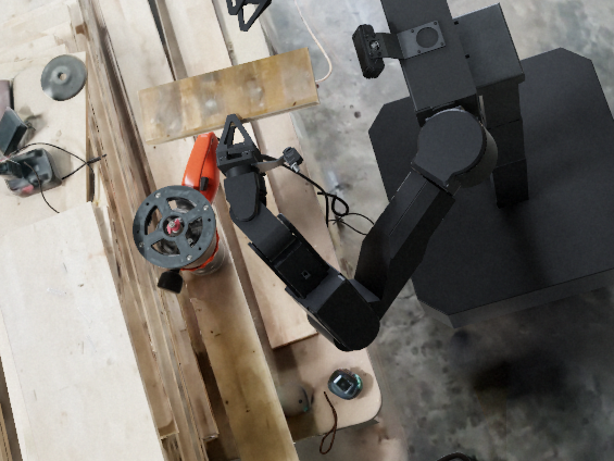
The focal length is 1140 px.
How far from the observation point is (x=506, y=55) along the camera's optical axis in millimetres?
2148

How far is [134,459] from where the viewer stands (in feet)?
6.570

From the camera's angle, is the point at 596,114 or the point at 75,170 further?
the point at 596,114

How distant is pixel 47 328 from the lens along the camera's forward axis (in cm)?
209.0

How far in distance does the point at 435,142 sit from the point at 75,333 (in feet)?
2.426

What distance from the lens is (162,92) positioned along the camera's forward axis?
6.554 ft

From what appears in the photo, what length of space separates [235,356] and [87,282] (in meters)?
0.383

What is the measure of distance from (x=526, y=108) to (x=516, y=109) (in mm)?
721

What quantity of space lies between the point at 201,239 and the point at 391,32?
1.721ft

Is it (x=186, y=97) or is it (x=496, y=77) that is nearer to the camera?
(x=186, y=97)

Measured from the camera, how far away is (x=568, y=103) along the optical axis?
3.012 metres

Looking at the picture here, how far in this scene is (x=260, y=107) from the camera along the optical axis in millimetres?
1957

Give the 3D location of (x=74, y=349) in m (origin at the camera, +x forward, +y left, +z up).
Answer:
(2.071, 0.428, -0.220)

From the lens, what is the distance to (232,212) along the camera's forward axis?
1.898m

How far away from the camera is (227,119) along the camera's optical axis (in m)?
1.955

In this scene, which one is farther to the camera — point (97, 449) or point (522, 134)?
point (522, 134)

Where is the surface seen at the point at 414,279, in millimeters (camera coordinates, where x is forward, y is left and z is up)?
(2978, -277, -128)
